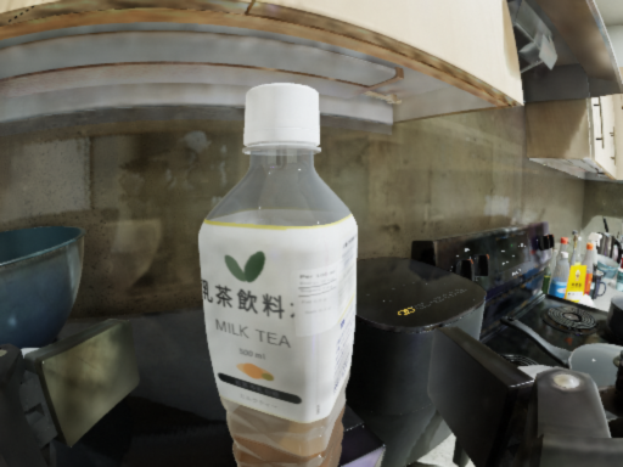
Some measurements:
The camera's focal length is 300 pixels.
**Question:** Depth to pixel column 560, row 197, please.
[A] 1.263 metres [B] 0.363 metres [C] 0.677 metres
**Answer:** A

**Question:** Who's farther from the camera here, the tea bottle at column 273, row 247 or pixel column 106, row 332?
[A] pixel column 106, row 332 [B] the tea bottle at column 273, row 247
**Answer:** B

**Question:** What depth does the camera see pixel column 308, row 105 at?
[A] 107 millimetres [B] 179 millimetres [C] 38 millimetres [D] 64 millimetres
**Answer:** A

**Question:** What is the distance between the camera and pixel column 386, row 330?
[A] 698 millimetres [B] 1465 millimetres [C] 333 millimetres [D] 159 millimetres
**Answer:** C

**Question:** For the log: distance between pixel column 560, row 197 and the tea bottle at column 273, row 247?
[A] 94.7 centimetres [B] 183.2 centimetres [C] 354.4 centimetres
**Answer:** B

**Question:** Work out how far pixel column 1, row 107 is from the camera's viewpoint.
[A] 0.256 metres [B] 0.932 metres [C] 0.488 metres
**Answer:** A

